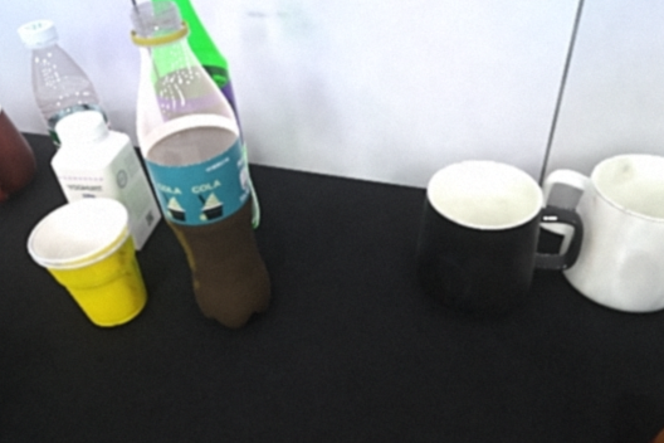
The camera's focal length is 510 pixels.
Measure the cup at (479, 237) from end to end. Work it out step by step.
Actual size ≈ 12.0 cm
Opposite edges: (420, 228), (579, 254)
Size in pixels = √((579 − 420)² + (254 − 228)²) = 161 px
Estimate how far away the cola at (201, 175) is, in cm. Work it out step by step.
Actual size ≈ 22.7 cm
Opposite edges: (144, 2), (248, 316)
Size in pixels = √((248 − 144)² + (316 − 2)²) = 331 px
Distance = focal length × actual size / size in pixels = 510 × 22.7 / 331 = 35.0 cm
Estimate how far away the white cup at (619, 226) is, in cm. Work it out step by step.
Actual size ≈ 12.1 cm
Opposite edges: (590, 299), (648, 154)
Size in pixels = √((648 − 590)² + (299 − 154)²) = 156 px
Distance = focal length × actual size / size in pixels = 510 × 12.1 / 156 = 39.6 cm
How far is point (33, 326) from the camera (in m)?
0.44
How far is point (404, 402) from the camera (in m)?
0.36
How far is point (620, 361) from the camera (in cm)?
36.6
